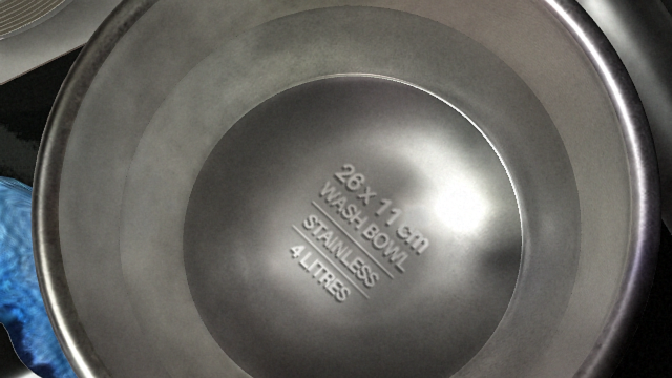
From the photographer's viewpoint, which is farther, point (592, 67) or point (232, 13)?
point (232, 13)

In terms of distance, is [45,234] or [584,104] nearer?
[45,234]

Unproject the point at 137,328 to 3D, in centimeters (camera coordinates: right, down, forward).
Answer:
(-9.0, 6.3, 43.7)

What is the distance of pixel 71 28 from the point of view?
60.1 centimetres

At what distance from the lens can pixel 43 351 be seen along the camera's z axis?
53.9cm

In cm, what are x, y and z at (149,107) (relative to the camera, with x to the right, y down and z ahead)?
(-8.9, -3.9, 46.1)

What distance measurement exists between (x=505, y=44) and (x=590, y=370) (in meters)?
0.16

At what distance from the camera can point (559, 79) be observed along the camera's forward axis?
433mm

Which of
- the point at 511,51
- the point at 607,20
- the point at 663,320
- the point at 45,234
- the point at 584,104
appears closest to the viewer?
the point at 45,234

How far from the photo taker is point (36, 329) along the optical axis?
1.771 feet

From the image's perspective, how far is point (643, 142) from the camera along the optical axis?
38.9 cm

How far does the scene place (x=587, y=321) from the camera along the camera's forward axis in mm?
398

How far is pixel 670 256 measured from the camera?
540 mm

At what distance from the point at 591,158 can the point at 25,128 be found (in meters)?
0.34

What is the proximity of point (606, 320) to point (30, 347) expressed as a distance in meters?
0.33

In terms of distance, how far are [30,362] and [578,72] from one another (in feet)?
1.11

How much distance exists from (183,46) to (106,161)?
0.07 metres

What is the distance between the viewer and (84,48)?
1.364 feet

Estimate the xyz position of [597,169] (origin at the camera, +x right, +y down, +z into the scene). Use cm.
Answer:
(11.5, -0.9, 42.2)

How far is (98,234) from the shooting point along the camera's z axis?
1.420ft

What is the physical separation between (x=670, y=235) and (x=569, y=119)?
145 millimetres

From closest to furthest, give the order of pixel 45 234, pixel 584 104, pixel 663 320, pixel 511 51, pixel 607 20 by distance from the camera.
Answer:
pixel 45 234
pixel 584 104
pixel 511 51
pixel 663 320
pixel 607 20

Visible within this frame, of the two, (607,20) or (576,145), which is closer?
(576,145)
